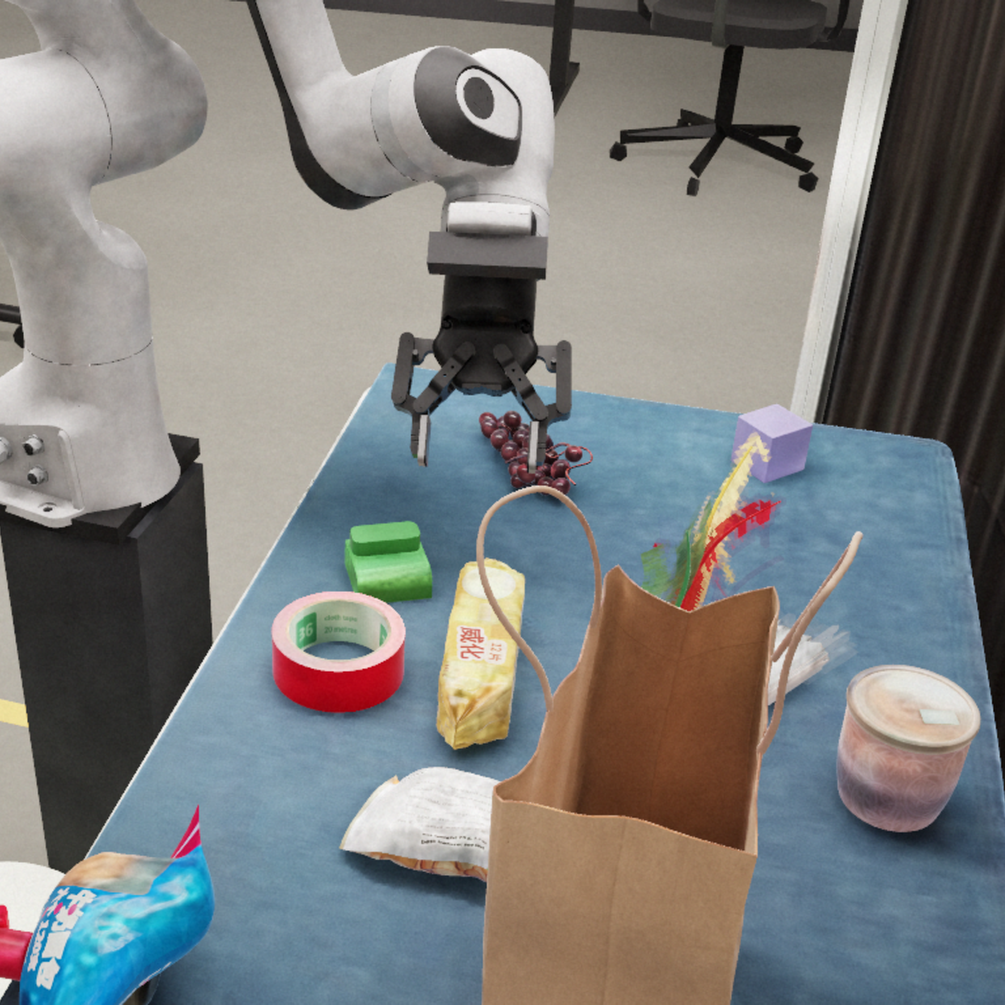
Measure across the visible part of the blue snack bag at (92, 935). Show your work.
Physical size ≈ 11.0 cm
Opposite edges: (22, 970), (211, 879)
Apparent size = √((211 - 22)² + (970 - 879)²) = 210 px
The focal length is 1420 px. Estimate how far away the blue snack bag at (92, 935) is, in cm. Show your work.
Distance from the camera = focal length · physical size / apparent size = 1420 · 11.0 / 210 = 74.4 cm
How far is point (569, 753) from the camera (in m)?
0.768
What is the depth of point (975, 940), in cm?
88.7
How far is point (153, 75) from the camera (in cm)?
113.2
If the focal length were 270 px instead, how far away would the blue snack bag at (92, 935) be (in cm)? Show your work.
Distance from the camera = focal length · physical size / apparent size = 270 · 11.0 / 210 = 14.1 cm
